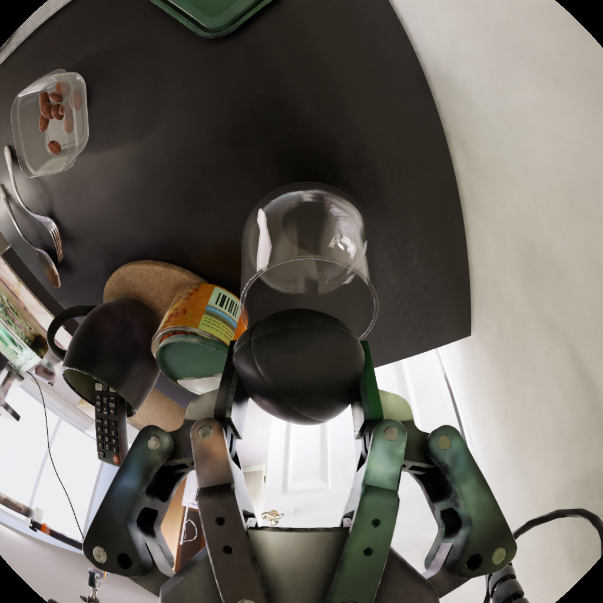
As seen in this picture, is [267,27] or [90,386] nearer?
[267,27]

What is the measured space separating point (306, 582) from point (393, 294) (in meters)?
0.25

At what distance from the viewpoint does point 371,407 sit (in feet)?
0.29

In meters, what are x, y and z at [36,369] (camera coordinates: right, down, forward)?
(-0.560, 0.144, 0.364)

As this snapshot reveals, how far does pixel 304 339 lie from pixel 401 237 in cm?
17.0

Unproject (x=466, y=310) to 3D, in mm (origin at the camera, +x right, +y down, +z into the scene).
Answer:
(192, 10, 276)

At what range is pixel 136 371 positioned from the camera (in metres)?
0.21

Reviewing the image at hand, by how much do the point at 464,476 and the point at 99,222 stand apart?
0.32 metres

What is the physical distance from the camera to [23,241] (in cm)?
21.6

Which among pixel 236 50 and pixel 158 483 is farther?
pixel 236 50

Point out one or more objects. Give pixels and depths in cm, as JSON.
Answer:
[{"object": "spoon", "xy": [53, 270], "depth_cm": 24.2}, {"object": "silver fork", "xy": [44, 219], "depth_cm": 19.6}, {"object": "round green lid", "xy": [199, 361], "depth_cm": 22.5}, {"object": "black container", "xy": [130, 360], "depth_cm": 20.9}]

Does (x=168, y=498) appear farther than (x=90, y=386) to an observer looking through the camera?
No

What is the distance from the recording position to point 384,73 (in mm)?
135

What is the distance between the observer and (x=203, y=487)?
0.06 m

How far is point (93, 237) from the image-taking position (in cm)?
22.2

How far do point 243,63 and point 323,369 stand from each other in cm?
19.7

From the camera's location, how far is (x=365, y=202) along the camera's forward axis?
0.20m

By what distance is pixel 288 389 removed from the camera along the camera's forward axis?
0.09 metres
